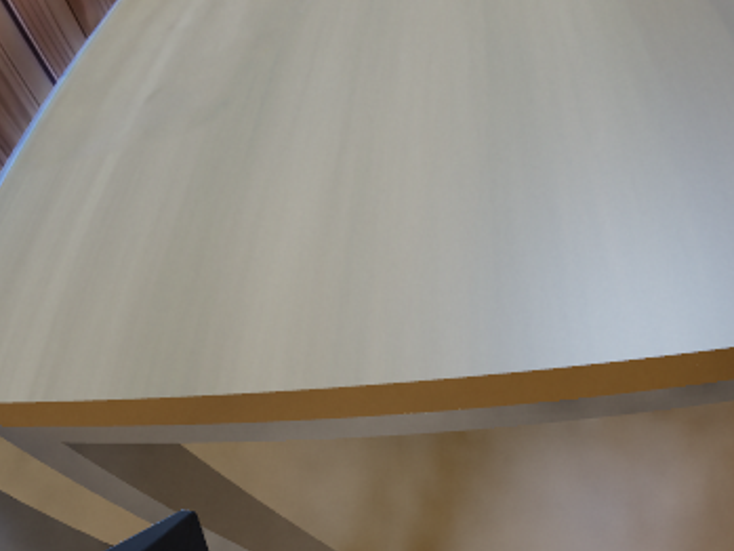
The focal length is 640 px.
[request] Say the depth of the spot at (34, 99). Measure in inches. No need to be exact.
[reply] Roughly 17 inches
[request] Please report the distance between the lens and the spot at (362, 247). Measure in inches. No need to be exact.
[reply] Roughly 8 inches
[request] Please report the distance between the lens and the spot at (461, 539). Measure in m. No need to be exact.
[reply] Roughly 0.84 metres
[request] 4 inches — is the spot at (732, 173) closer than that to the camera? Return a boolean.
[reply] False
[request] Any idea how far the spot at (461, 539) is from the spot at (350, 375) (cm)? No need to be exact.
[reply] Roughly 76 centimetres
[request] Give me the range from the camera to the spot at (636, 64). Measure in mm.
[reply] Roughly 219 millimetres
